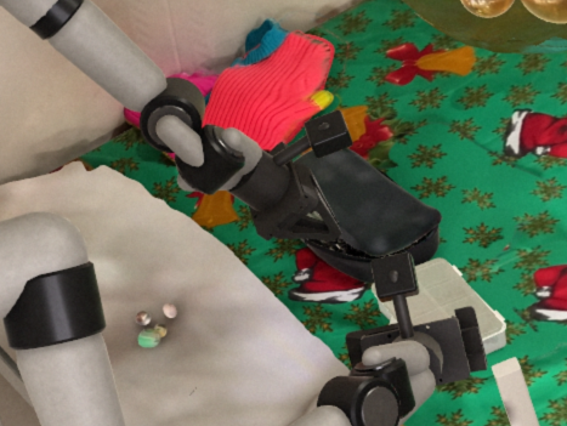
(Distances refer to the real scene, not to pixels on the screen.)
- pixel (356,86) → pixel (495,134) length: 0.2m
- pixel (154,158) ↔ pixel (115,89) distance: 0.5m
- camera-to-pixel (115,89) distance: 2.5m
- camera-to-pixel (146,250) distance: 2.8m
